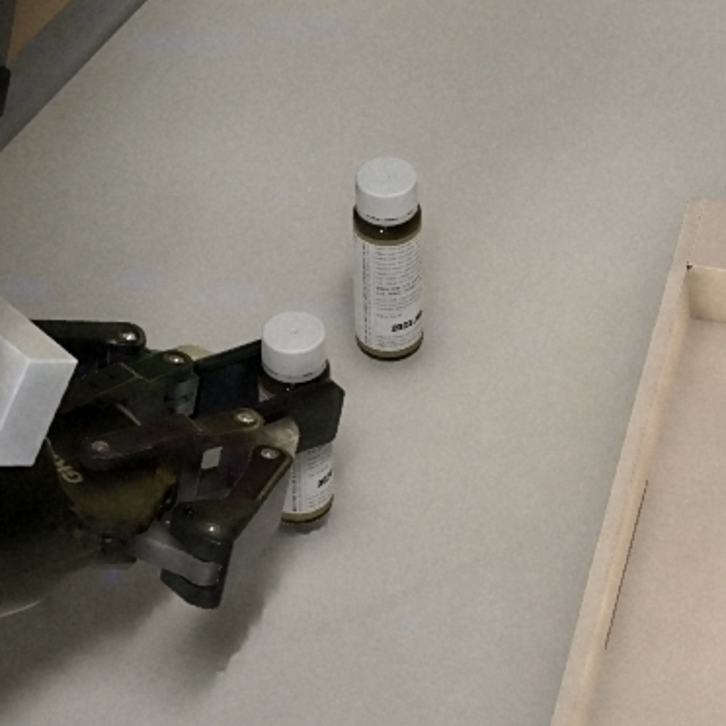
**Question:** From where this photo was taken, how far away is the surface at <449, 241>?
[A] 280 centimeters
[B] 157 centimeters
[C] 502 centimeters
**Answer:** B

**Question:** From where this photo was taken, how far away is the surface at <403, 555>?
[A] 145 centimeters
[B] 67 centimeters
[C] 31 centimeters
**Answer:** A

**Question:** From where this photo was taken, how far away is the surface at <274, 71>?
[A] 359 centimeters
[B] 164 centimeters
[C] 1722 centimeters
[D] 786 centimeters
**Answer:** B

**Question:** From where this photo was taken, how far away is the surface at <684, 233>?
[A] 101 centimeters
[B] 153 centimeters
[C] 231 centimeters
**Answer:** B

**Question:** From where this photo was taken, how far away is the surface at <157, 508>?
[A] 263 centimeters
[B] 512 centimeters
[C] 70 centimeters
[D] 135 centimeters
**Answer:** D

**Question:** From where this photo was taken, how far away is the surface at <315, 211>?
[A] 158 centimeters
[B] 314 centimeters
**Answer:** A

**Question:** Need depth of the surface at <619, 377> from the camera.
[A] 330 centimeters
[B] 151 centimeters
[C] 32 centimeters
[D] 69 centimeters
**Answer:** B

